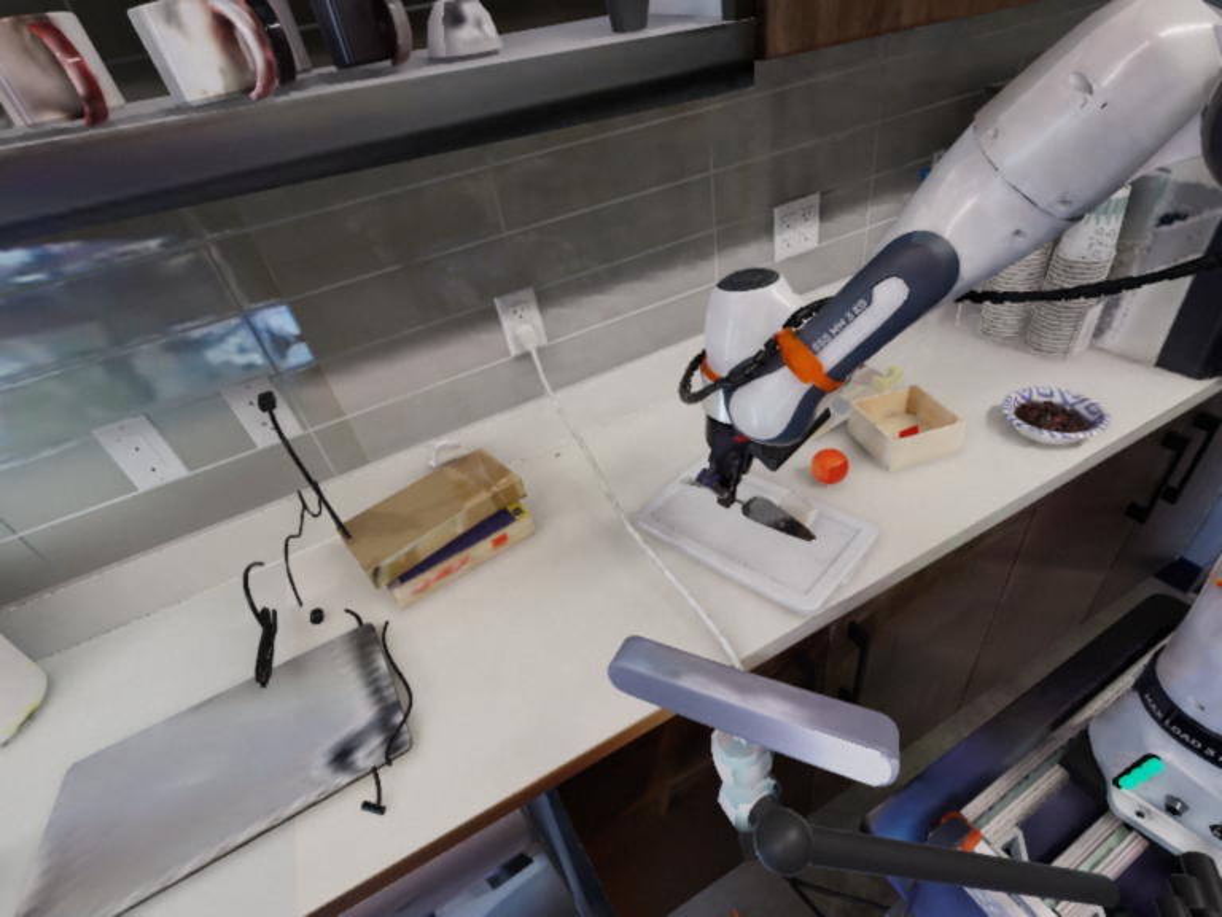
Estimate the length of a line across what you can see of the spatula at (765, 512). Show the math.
Physical span ~ 11.9 cm
Edge pixels: (732, 498), (809, 530)
Span in the image = sqrt((809 - 732)**2 + (530 - 498)**2) = 83 px
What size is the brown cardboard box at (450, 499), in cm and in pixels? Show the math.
Physical span ~ 27.5 cm
Edge pixels: (356, 559), (504, 465)
Span in the image = sqrt((504 - 356)**2 + (559 - 465)**2) = 175 px
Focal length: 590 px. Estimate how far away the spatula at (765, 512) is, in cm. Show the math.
Distance = focal length * physical span / span in the image = 590 * 11.9 / 83 = 84.6 cm
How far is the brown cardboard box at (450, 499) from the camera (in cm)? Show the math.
Distance = focal length * physical span / span in the image = 590 * 27.5 / 175 = 92.7 cm
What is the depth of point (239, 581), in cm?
103.0
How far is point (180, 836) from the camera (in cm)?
68.1
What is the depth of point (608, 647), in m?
0.811
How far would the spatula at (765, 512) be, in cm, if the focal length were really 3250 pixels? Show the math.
Distance = focal length * physical span / span in the image = 3250 * 11.9 / 83 = 466.0 cm
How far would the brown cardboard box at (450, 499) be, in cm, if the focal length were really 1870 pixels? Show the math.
Distance = focal length * physical span / span in the image = 1870 * 27.5 / 175 = 293.9 cm
